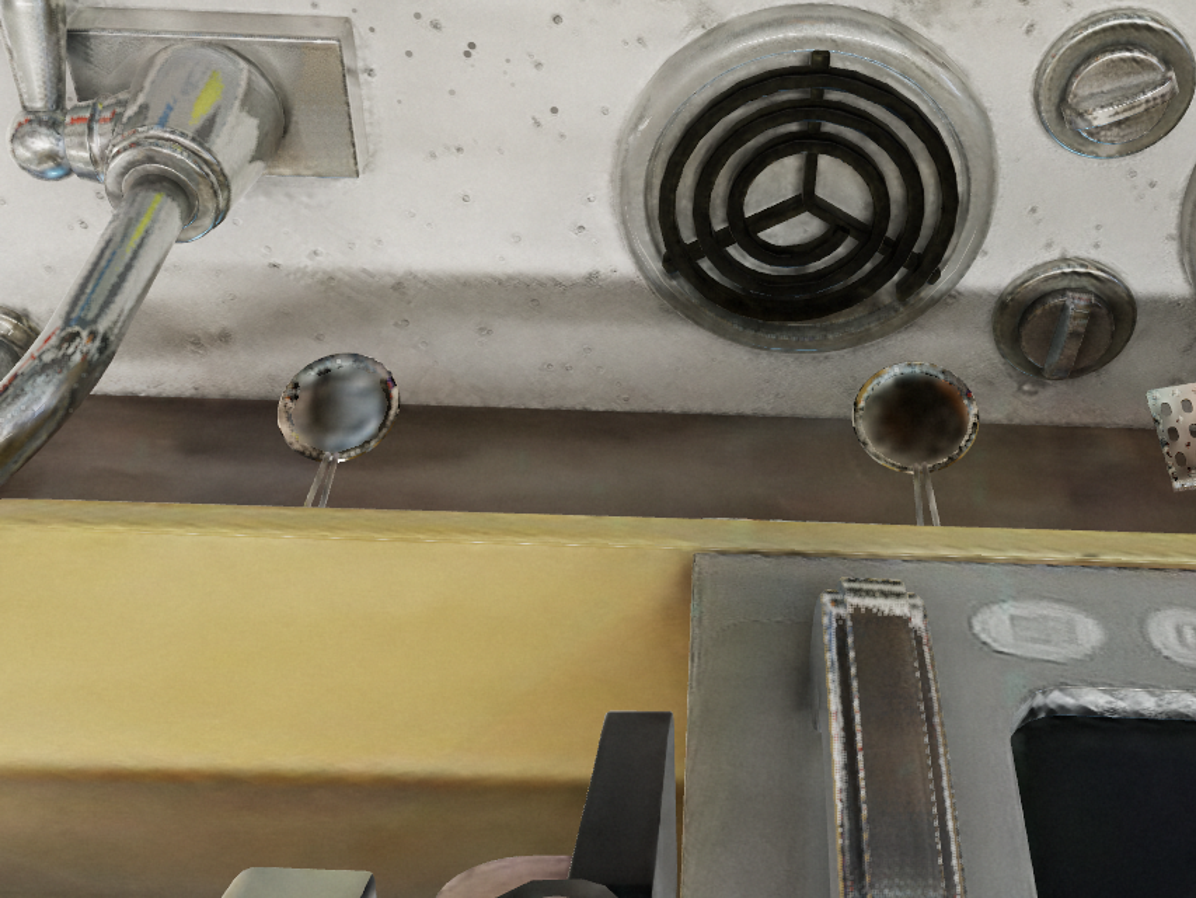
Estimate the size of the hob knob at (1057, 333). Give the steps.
Real size ≈ 3.5 cm
Edge pixels: (1024, 354), (1107, 304)
Size in pixels = √((1107 − 1024)² + (354 − 304)²) = 97 px
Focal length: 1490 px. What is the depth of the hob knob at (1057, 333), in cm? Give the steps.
Depth = focal length × real size ÷ size in pixels = 1490 × 3.5 ÷ 97 = 53.8 cm
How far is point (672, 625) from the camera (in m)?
0.32
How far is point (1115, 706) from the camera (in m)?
0.28
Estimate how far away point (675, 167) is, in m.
0.50
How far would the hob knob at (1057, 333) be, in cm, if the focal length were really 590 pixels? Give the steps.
Depth = focal length × real size ÷ size in pixels = 590 × 3.5 ÷ 97 = 21.3 cm
